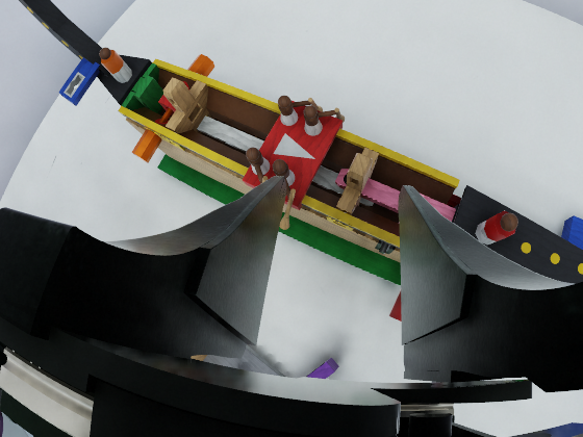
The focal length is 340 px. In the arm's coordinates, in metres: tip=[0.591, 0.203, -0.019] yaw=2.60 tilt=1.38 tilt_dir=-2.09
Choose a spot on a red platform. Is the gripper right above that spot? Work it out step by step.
Red platform: at (312, 128)
Going straight down, the gripper lands at: (358, 220)
Offset right in the picture ≈ -0.029 m
Offset up in the picture ≈ 0.050 m
Picture right, in the arm's axes = (cos(yaw), sin(yaw)) = (cos(2.60), sin(2.60)) = (-0.857, 0.516)
Picture up, in the arm's axes = (-sin(yaw), cos(yaw)) = (-0.516, -0.857)
Move = offset right · picture right + offset up · picture up = -0.029 · (-0.857, 0.516) + 0.050 · (-0.516, -0.857) = (-0.001, -0.058) m
New position = tip + move = (0.591, 0.203) + (-0.001, -0.058) = (0.590, 0.145) m
Distance to move = √((-0.001)² + (-0.058)²) = 0.058 m
Lined up (within 0.02 m)? 0.058 ≥ 0.02, so no
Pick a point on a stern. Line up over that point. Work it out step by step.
Stern: at (121, 69)
Going straight down, the gripper lands at: (358, 220)
Offset right in the picture ≈ -0.189 m
Offset up in the picture ≈ 0.094 m
Picture right, in the arm's axes = (cos(yaw), sin(yaw)) = (cos(2.60), sin(2.60)) = (-0.857, 0.516)
Picture up, in the arm's axes = (-sin(yaw), cos(yaw)) = (-0.516, -0.857)
Move = offset right · picture right + offset up · picture up = -0.189 · (-0.857, 0.516) + 0.094 · (-0.516, -0.857) = (0.113, -0.178) m
New position = tip + move = (0.591, 0.203) + (0.113, -0.178) = (0.704, 0.025) m
Distance to move = √(0.113² + (-0.178)²) = 0.211 m
Lined up to begin with (within 0.02 m)? 0.211 ≥ 0.02, so no
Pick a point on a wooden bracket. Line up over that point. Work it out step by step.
Wooden bracket: at (184, 105)
Going straight down, the gripper lands at: (358, 220)
Offset right in the picture ≈ -0.126 m
Offset up in the picture ≈ 0.068 m
Picture right, in the arm's axes = (cos(yaw), sin(yaw)) = (cos(2.60), sin(2.60)) = (-0.857, 0.516)
Picture up, in the arm's axes = (-sin(yaw), cos(yaw)) = (-0.516, -0.857)
Move = offset right · picture right + offset up · picture up = -0.126 · (-0.857, 0.516) + 0.068 · (-0.516, -0.857) = (0.073, -0.123) m
New position = tip + move = (0.591, 0.203) + (0.073, -0.123) = (0.664, 0.080) m
Distance to move = √(0.073² + (-0.123)²) = 0.143 m
Lined up to begin with (within 0.02 m)? 0.143 ≥ 0.02, so no
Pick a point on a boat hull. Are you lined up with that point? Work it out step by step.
Boat hull: at (237, 162)
Going straight down, the gripper lands at: (358, 220)
Offset right in the picture ≈ -0.082 m
Offset up in the picture ≈ 0.032 m
Picture right, in the arm's axes = (cos(yaw), sin(yaw)) = (cos(2.60), sin(2.60)) = (-0.857, 0.516)
Picture up, in the arm's axes = (-sin(yaw), cos(yaw)) = (-0.516, -0.857)
Move = offset right · picture right + offset up · picture up = -0.082 · (-0.857, 0.516) + 0.032 · (-0.516, -0.857) = (0.054, -0.070) m
New position = tip + move = (0.591, 0.203) + (0.054, -0.070) = (0.645, 0.133) m
Distance to move = √(0.054² + (-0.070)²) = 0.088 m
Lined up (within 0.02 m)? 0.088 ≥ 0.02, so no
